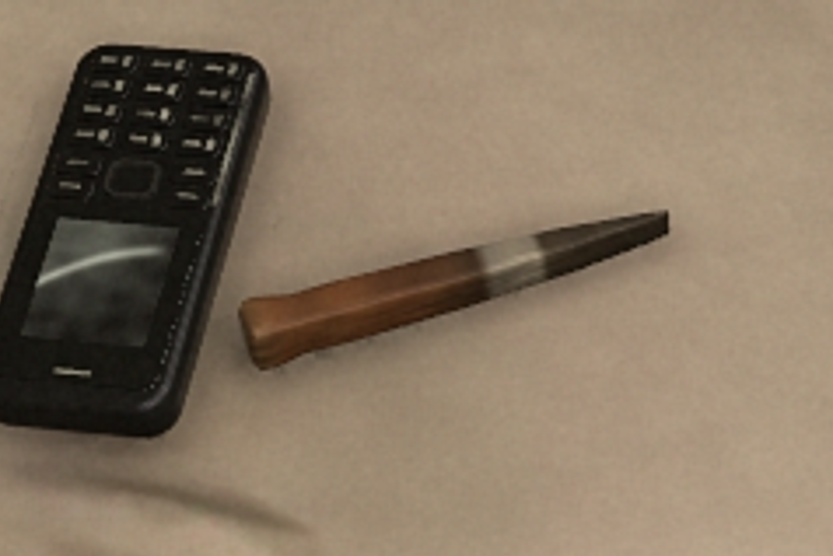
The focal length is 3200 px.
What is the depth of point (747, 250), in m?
0.762
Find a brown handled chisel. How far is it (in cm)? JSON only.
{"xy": [404, 291], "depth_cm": 74.7}
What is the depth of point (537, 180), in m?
0.779
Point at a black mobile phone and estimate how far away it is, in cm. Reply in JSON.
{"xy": [110, 176], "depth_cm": 77.1}
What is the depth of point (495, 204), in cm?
77.6
